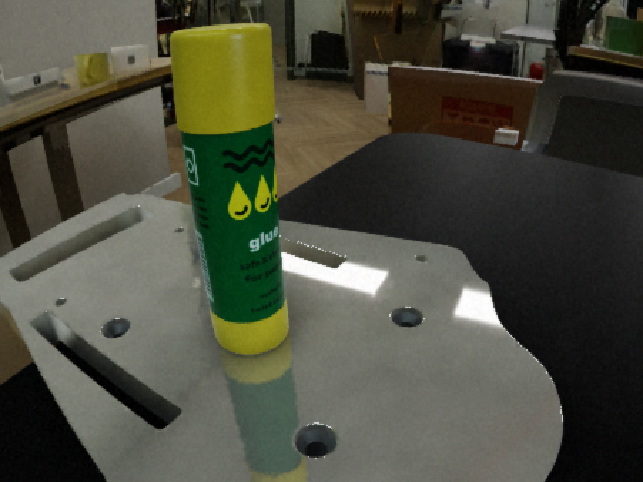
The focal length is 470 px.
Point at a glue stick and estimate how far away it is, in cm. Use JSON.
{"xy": [234, 170], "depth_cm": 13.4}
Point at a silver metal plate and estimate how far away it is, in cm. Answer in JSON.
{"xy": [402, 394], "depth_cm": 15.2}
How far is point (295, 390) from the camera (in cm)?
15.3
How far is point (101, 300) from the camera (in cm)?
19.3
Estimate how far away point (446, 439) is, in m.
0.13
